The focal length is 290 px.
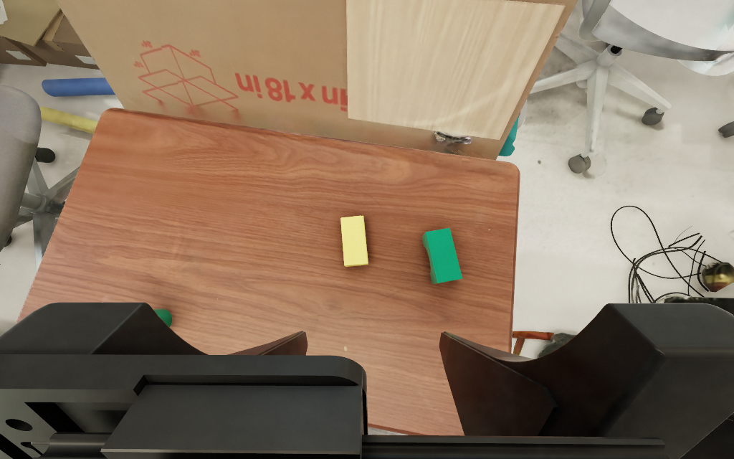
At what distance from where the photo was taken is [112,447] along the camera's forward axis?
3.2cm

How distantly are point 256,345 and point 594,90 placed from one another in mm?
1382

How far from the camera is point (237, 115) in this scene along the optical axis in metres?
0.446

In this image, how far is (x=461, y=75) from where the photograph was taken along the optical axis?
341 mm

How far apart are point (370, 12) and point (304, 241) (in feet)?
0.880

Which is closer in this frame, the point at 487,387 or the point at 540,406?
the point at 540,406

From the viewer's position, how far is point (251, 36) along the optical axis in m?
0.351

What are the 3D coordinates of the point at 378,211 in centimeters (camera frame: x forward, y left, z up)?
(36.9, -1.4, 2.3)

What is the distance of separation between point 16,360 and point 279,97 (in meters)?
0.430

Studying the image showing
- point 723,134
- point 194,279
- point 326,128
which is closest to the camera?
point 194,279

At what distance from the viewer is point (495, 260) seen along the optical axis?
0.352 meters

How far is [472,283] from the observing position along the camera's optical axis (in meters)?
0.346

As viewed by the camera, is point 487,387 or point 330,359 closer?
point 330,359

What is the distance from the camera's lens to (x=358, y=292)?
34.7cm

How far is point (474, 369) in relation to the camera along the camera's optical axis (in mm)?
107

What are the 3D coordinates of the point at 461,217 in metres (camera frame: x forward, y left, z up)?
(0.365, -0.121, 0.015)

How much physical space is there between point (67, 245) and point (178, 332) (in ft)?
0.634

